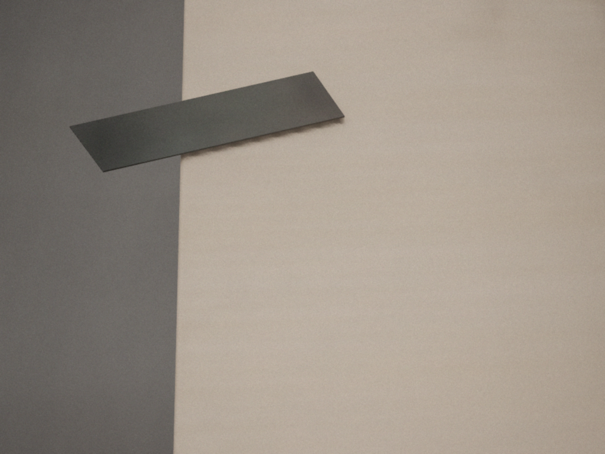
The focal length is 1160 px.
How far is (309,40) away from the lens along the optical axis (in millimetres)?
315

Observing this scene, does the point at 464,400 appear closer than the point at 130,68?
Yes

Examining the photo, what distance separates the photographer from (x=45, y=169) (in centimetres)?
119.9

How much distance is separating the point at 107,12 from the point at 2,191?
1.066ft

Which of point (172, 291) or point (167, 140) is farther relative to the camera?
point (172, 291)

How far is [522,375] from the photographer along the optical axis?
9.16 inches

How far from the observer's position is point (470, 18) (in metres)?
0.323

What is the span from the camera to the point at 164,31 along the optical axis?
1376 mm

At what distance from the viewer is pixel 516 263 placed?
0.255 metres

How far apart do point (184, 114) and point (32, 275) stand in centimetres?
83.8

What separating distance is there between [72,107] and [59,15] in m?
0.180

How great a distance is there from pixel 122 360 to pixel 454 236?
2.598 feet

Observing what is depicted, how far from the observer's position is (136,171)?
1.199 meters

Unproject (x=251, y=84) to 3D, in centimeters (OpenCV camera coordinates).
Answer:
(-1.3, -3.7, 30.0)

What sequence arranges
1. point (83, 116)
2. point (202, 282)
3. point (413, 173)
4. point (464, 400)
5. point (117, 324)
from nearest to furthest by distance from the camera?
point (464, 400)
point (202, 282)
point (413, 173)
point (117, 324)
point (83, 116)

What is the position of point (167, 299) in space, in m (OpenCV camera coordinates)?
(-0.124, 0.067, 1.072)

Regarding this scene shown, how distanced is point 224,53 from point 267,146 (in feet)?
0.132

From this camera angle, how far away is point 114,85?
1301mm

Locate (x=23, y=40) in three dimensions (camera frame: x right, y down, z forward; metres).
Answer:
(-0.326, -0.218, 1.362)

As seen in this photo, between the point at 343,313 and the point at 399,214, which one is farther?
the point at 399,214

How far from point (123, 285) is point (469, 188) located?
84.0 centimetres

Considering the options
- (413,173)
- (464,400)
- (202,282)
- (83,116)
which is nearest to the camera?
(464,400)

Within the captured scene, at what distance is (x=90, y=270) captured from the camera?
109.8 centimetres
